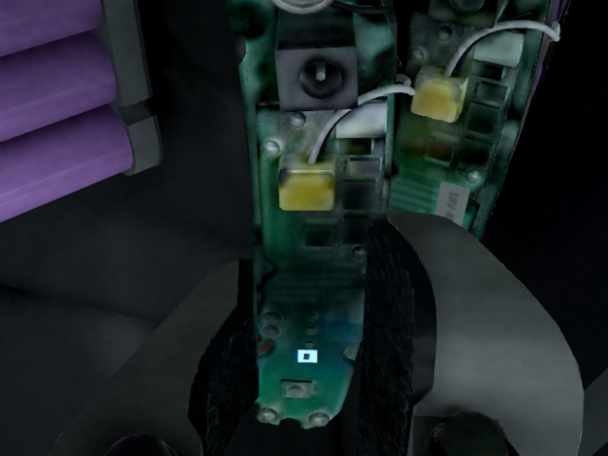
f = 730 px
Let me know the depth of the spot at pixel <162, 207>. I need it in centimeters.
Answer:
25.7 centimeters
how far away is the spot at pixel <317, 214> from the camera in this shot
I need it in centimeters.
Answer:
12.1 centimeters
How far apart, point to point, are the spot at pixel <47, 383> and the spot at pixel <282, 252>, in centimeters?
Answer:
16.5 centimeters
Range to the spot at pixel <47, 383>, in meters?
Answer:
0.257 meters
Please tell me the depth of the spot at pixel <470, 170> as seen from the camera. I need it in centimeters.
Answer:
13.9 centimeters
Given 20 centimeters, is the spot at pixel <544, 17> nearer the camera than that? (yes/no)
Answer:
yes
